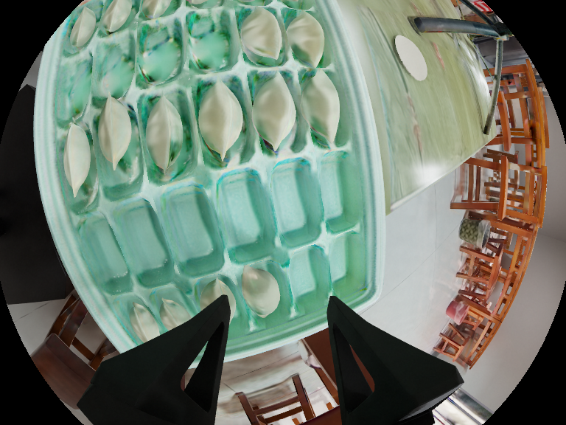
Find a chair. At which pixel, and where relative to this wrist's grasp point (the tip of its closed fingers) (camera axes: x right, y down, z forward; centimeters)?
(500, 206), offset (137.6, -9.0, 62.9)

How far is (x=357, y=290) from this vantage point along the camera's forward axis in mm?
166

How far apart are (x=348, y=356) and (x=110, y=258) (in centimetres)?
16.7

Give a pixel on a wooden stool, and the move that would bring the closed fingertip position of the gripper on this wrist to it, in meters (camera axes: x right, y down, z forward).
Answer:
[78,311], offset (-0.527, 0.204, 0.175)

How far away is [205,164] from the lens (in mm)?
108

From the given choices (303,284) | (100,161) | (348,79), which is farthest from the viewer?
(303,284)

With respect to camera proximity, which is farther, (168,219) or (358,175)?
(358,175)

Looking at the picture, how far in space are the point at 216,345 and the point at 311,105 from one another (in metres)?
0.148

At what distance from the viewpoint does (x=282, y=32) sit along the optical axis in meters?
0.106

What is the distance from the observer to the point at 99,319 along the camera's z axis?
8.6 cm

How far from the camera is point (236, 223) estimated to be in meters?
0.136

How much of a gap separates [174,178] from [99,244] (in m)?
0.083

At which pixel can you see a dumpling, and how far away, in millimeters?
[255,29], 91 millimeters

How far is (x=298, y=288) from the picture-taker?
0.536 feet

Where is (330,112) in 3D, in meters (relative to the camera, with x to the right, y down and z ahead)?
(0.031, -0.064, 0.116)

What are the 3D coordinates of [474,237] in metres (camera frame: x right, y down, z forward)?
(1.557, 0.201, 1.096)

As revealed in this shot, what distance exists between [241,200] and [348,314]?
96 mm

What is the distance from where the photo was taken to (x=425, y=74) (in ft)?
0.556

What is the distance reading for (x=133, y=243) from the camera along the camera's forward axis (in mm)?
112
